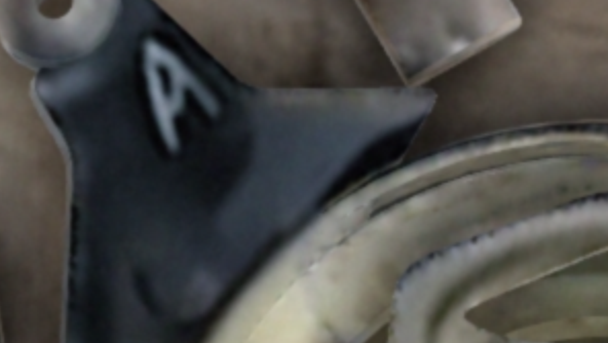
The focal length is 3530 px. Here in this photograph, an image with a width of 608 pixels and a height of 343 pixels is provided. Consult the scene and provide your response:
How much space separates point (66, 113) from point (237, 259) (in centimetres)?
3.1

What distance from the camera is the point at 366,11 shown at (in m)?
0.504

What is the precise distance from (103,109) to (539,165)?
6.1 centimetres

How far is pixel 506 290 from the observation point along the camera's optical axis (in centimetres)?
47.2

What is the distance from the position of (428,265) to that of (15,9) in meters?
0.067

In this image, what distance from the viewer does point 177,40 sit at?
0.487 m

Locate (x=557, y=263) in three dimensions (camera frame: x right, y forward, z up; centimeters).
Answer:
(3.4, 47.3, -1.2)

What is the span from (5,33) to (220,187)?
36 mm

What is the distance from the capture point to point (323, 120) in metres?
0.489

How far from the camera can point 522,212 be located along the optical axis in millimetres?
487

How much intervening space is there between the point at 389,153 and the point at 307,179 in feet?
0.040

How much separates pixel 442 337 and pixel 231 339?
3.2 cm

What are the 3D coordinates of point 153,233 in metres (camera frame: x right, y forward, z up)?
(-0.021, 0.483, -0.008)

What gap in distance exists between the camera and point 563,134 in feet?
1.605

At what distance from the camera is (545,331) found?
1.589ft

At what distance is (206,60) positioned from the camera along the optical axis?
487 millimetres

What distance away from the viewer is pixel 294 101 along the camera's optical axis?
48.9cm

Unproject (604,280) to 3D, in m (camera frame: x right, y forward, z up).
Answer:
(0.041, 0.484, -0.015)
